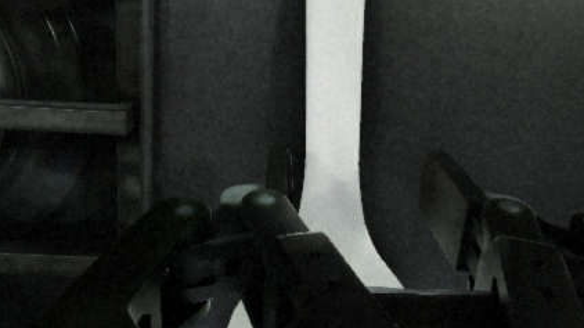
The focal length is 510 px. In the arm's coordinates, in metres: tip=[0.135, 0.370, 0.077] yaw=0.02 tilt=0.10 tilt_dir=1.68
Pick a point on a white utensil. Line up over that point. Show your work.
White utensil: pixel (335, 69)
Going straight down, the gripper lands at: (348, 160)
Error right in the image ≈ -0.007 m
Error up in the image ≈ 0.032 m
Image right, in the arm's axes = (cos(yaw), sin(yaw)) = (cos(0.02), sin(0.02)) = (1.000, 0.020)
Image up, in the arm's axes = (-sin(yaw), cos(yaw)) = (-0.020, 1.000)
Move = error right × image right + error up × image up = -0.007 × (1.000, 0.020) + 0.032 × (-0.020, 1.000) = (-0.008, 0.032) m
Goal = tip + move = (0.135, 0.370) + (-0.008, 0.032) = (0.127, 0.402) m
Distance to move = √((-0.008)² + 0.032²) = 0.033 m
Already lined up (within 0.02 m)? 0.033 ≥ 0.02, so no
